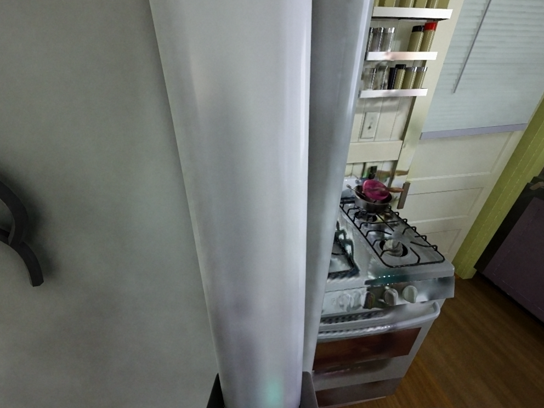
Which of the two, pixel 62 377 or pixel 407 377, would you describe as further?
pixel 407 377

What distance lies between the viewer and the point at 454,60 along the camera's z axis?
1040mm

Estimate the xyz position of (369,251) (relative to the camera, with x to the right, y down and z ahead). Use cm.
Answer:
(37.4, 18.0, 84.4)

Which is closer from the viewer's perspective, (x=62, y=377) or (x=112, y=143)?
(x=112, y=143)

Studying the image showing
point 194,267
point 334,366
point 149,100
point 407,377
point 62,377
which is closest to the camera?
point 149,100

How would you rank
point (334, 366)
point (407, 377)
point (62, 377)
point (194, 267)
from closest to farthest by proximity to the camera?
point (194, 267), point (62, 377), point (334, 366), point (407, 377)

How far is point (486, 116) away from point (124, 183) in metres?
1.746

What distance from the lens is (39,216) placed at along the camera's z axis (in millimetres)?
83

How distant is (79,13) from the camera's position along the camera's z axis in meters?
0.054

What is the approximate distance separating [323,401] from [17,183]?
144.5 cm

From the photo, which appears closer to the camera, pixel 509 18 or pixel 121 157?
pixel 121 157

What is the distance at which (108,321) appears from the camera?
4.56 inches

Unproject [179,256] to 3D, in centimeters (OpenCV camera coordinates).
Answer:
(-3.9, 2.2, 9.4)

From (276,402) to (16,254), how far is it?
0.115 metres

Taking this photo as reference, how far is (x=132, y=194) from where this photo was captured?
0.259 ft

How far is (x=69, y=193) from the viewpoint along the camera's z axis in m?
0.078

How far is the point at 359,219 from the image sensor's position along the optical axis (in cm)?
107.5

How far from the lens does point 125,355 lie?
13.3 cm

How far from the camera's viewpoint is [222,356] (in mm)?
63

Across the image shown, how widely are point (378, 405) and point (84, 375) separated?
1.533m

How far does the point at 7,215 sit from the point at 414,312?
3.401 feet

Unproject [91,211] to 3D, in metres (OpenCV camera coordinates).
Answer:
(-0.066, 0.003, 0.082)

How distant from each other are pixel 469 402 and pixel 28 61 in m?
1.892
